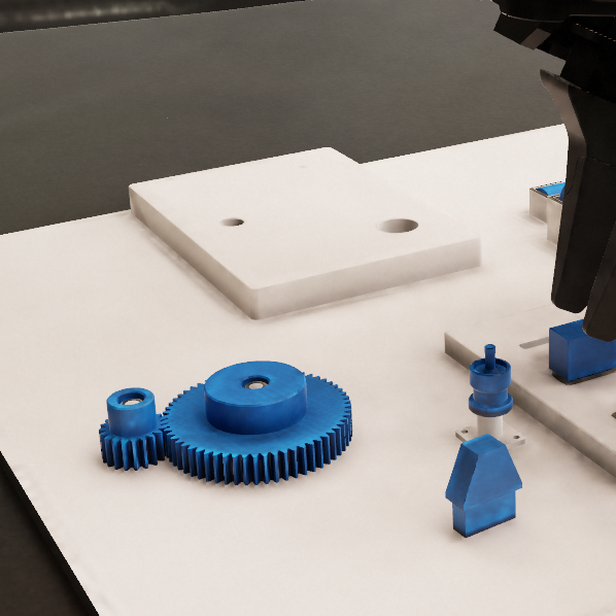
**Question:** Can you tell how far the blue round disc at <200, 430> is from the camera? Answer in a sentence.
**Answer:** Looking through the camera, the blue round disc at <200, 430> is about 0.488 meters away.

**Question:** What's the range from the camera to the blue stepped cylinder at <485, 397>? Answer in a sentence.
**Answer:** The distance from the camera to the blue stepped cylinder at <485, 397> is 0.478 meters.

**Question:** Could you check if the spot at pixel <10, 488> is closer to the camera than 1 meter? Return a boolean.
**Answer:** true

**Question:** how far apart the small blue gear at <133, 447> and the blue round disc at <200, 430>
Answer in a sentence.
**Answer:** The vector from the small blue gear at <133, 447> to the blue round disc at <200, 430> has a length of 0.022 meters.

**Question:** What's the distance from my viewpoint to the blue block at <478, 460>? Answer in a sentence.
**Answer:** The blue block at <478, 460> lies at roughly 0.428 meters from the camera.

**Question:** How far into the scene is the small blue gear at <133, 447>, counting from the camera? Answer in a sentence.
**Answer:** The small blue gear at <133, 447> is at a depth of 0.484 meters.

**Question:** From this vantage point, how far off is the spot at pixel <192, 356>? Tell me briefly.
**Answer:** The spot at pixel <192, 356> sits 0.563 meters from the camera.

**Question:** In this picture, how far from the camera is the spot at pixel <33, 44>? Answer in a sentence.
**Answer:** From where the picture was taken, the spot at pixel <33, 44> is about 1.071 meters away.

